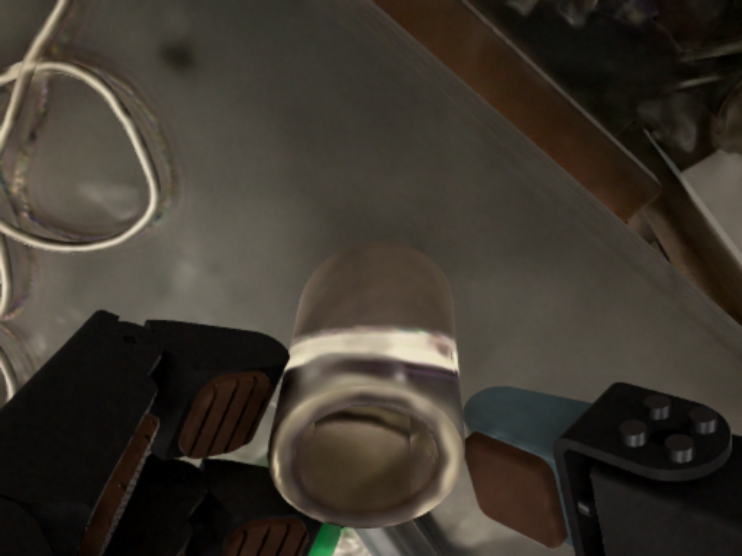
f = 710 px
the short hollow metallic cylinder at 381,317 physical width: 1.3in
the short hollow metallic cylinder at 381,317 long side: 2.3in
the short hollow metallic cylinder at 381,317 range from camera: 5.1in
